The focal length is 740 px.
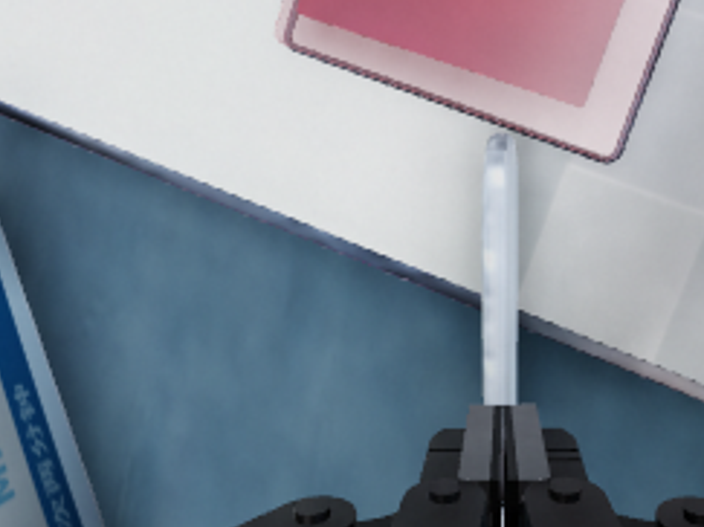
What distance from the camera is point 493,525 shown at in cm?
11.5

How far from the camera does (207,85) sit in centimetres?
19.5

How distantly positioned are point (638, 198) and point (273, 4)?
0.325ft

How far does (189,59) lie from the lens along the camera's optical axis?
0.196m

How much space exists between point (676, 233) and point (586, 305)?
2.6 cm

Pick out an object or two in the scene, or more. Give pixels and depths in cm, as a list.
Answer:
- white toothbrush (505, 285): 15.7 cm

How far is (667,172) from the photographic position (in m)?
0.154

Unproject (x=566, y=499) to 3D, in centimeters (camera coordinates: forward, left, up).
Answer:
(10.3, -3.1, -3.4)

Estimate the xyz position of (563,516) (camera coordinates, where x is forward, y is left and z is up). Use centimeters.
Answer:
(9.9, -2.9, -3.5)

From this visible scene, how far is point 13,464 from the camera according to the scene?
0.674ft

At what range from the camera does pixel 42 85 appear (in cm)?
21.3

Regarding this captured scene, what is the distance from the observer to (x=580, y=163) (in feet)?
0.529

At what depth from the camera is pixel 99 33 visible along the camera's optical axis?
0.205 metres
